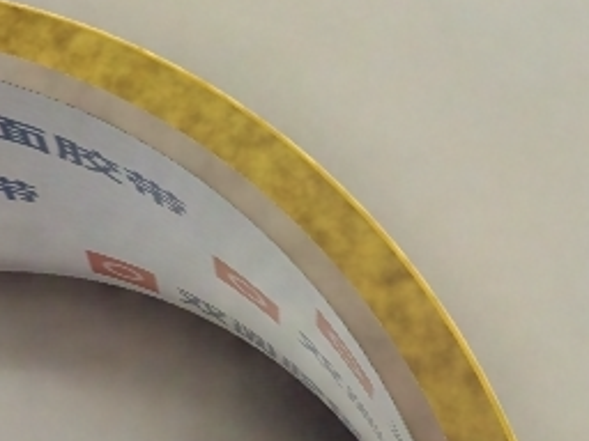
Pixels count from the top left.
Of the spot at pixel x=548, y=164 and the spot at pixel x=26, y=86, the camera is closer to the spot at pixel x=26, y=86.
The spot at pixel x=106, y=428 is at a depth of 121 mm.
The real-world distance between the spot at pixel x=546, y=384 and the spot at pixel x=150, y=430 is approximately 31 mm.
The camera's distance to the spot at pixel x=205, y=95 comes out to 85 mm.
